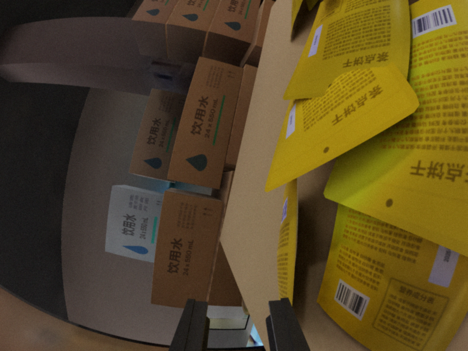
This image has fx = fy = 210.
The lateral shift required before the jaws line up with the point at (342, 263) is 0.10 m right.
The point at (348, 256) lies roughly 0.11 m from the fingertips.
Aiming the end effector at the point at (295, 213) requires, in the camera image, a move up.
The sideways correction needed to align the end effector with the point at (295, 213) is 0.06 m right.
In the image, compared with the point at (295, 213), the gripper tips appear lower.
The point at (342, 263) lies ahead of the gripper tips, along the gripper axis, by 0.05 m.
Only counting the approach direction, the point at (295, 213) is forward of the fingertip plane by 0.09 m.
